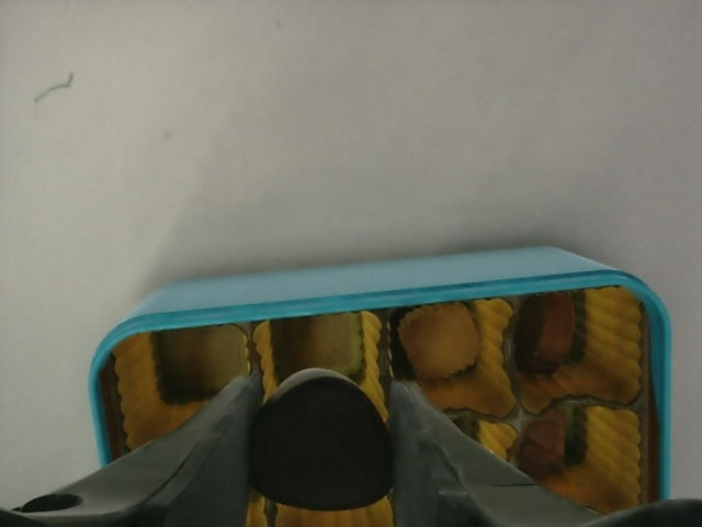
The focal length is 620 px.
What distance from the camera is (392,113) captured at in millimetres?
238

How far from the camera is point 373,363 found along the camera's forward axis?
22.1cm

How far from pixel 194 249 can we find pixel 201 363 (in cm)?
4.5

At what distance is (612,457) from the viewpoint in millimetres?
231

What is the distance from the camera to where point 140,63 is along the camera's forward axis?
228mm

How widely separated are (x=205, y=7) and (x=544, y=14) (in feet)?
0.417

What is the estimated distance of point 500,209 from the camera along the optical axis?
0.248 metres

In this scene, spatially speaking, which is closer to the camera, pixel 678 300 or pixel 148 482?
pixel 148 482

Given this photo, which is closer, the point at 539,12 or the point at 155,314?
the point at 155,314

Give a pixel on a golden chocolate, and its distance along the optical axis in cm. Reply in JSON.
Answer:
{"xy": [437, 352], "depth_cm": 23.3}

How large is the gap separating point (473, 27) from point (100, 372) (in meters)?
0.179

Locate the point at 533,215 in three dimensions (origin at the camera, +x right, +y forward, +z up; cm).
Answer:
(7.3, 25.0, 1.9)

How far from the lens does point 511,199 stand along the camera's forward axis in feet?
0.813

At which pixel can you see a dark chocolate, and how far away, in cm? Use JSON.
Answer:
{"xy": [294, 466], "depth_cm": 13.6}

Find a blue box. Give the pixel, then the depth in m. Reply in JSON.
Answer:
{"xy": [317, 284], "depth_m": 0.211}

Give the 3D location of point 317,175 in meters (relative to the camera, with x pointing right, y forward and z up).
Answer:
(-0.013, 0.240, 0.034)

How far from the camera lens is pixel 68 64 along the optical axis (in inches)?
8.89

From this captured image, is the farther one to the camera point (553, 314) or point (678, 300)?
point (678, 300)

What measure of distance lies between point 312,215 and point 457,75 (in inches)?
3.05

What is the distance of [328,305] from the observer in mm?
188
